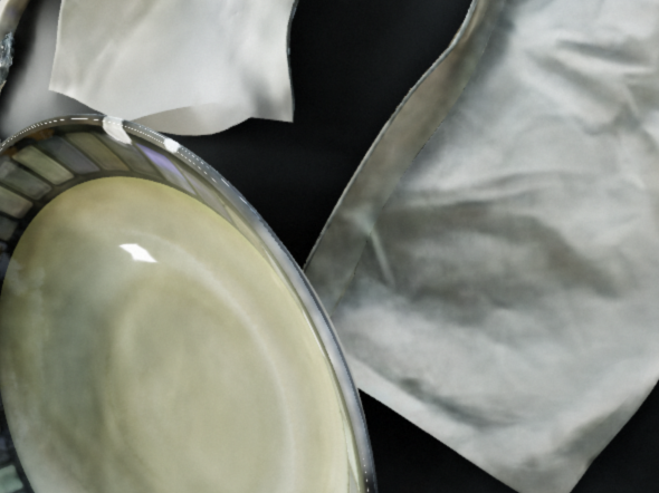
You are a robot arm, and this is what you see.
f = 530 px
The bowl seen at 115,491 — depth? 19.9 centimetres
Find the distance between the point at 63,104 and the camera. 22.2 centimetres
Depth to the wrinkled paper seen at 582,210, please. 13.0 centimetres
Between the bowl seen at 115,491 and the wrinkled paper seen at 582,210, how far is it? 21.0 centimetres
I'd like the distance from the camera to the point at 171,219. 16.5 centimetres
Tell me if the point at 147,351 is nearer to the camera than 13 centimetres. Nope
